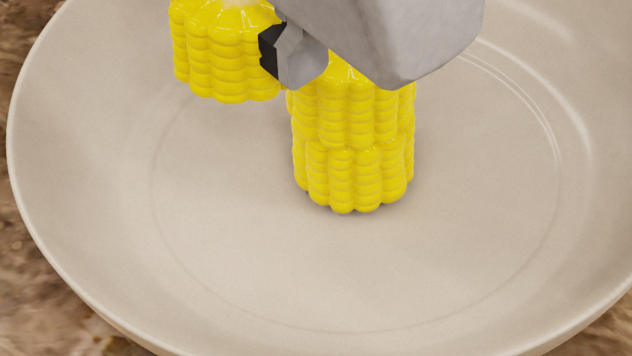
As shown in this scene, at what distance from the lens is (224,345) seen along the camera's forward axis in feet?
3.346

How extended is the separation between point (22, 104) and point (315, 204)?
11.2cm

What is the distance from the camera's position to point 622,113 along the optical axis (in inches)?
42.75

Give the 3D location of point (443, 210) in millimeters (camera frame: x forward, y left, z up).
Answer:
(1068, -46, -12)

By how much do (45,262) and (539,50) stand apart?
205 millimetres

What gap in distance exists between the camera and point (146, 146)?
43.05 inches

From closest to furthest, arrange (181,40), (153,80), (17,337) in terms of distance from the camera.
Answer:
(181,40) → (17,337) → (153,80)

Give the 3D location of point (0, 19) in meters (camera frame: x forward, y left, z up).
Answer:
(1.153, 0.123, 0.062)

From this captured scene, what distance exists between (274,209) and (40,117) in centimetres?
9.2

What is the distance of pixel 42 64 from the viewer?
108.6cm

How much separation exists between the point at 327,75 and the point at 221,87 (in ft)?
0.190

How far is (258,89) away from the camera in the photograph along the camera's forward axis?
976 millimetres

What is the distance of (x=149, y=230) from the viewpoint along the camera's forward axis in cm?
106.5

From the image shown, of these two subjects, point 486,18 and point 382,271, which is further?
point 486,18

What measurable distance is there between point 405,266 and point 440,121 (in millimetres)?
73

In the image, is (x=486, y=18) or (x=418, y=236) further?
(x=486, y=18)

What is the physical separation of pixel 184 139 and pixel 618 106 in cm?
16.1

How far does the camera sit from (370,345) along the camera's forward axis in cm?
102.4

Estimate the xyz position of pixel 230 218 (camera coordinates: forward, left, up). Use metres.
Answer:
(1.069, 0.031, -0.015)

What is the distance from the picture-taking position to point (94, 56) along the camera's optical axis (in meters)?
1.105

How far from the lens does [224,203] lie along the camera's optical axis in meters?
1.074

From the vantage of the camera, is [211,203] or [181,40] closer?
[181,40]

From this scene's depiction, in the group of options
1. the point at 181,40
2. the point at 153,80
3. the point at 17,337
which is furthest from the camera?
the point at 153,80
